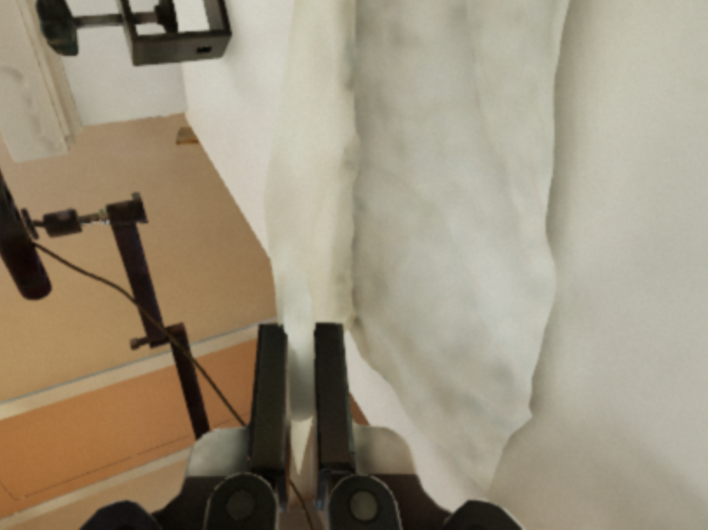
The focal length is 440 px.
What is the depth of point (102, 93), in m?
0.545
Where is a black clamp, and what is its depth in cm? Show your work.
Position in the image: (168, 47)
Endpoints: (38, 19), (228, 19)
Size in the image = 228 − 38 = 190 px
Physical size ≈ 12.6 cm
Depth = focal length × physical size / size in the image = 440 × 12.6 / 190 = 29.2 cm
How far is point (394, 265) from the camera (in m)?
0.178
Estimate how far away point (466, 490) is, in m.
0.182
